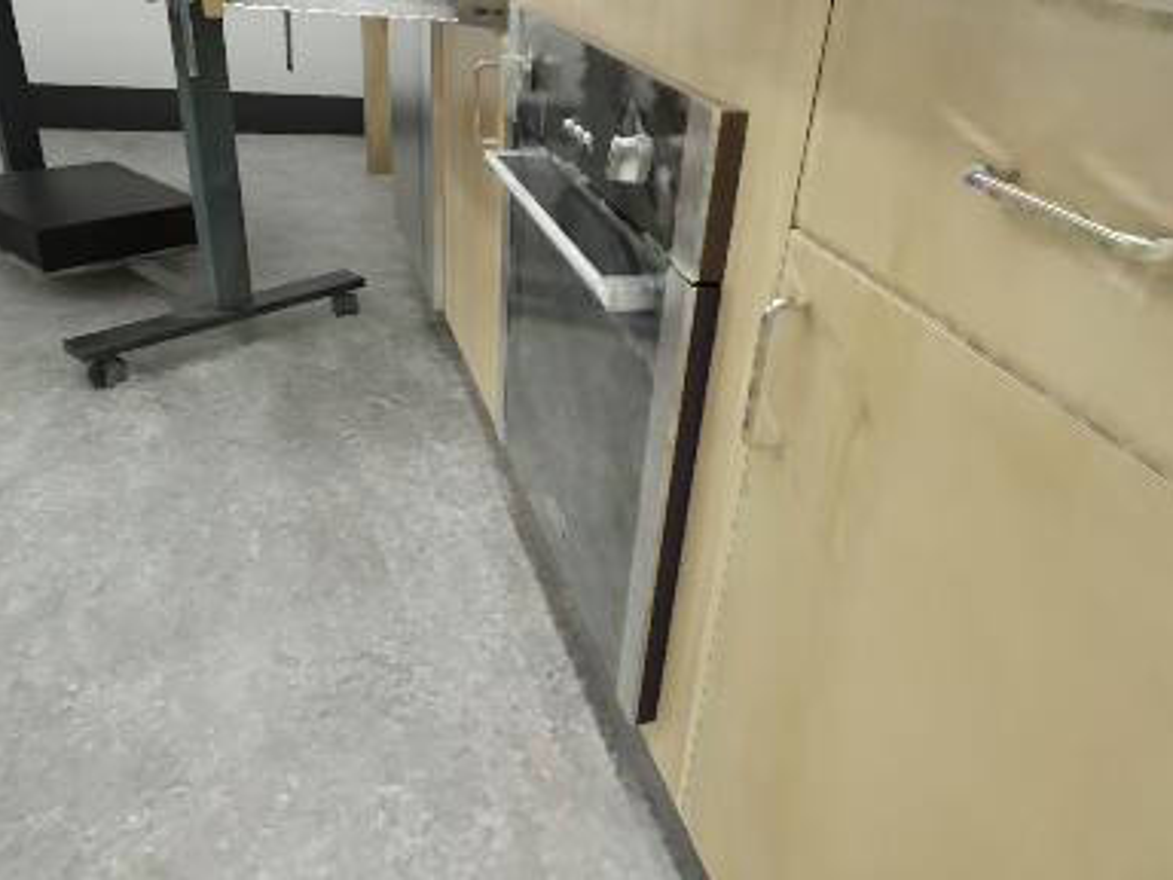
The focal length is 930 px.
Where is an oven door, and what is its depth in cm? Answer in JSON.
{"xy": [572, 435], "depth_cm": 101.4}
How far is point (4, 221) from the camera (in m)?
1.90
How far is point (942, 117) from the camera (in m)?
0.46
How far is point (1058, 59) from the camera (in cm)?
38.7
